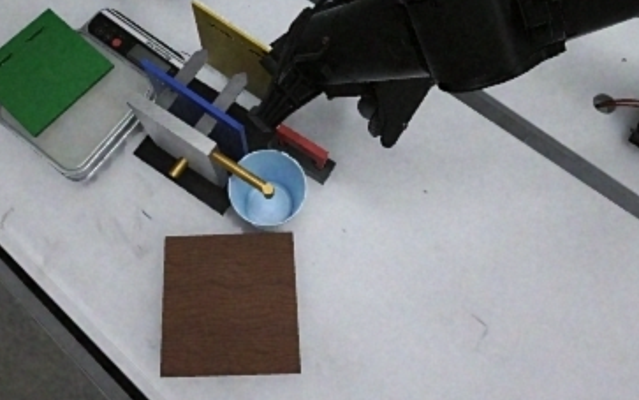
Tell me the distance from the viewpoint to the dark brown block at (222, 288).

Approximately 46.3 centimeters.

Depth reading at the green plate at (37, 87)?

Approximately 49.2 centimeters.

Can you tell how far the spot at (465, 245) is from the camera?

Approximately 54.2 centimeters.

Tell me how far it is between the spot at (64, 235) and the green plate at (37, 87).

Approximately 17.2 centimeters.

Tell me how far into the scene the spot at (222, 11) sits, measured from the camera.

Approximately 58.4 centimeters.

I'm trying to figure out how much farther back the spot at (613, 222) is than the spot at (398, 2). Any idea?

Approximately 29.3 centimeters.

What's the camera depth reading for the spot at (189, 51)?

Approximately 56.6 centimeters.

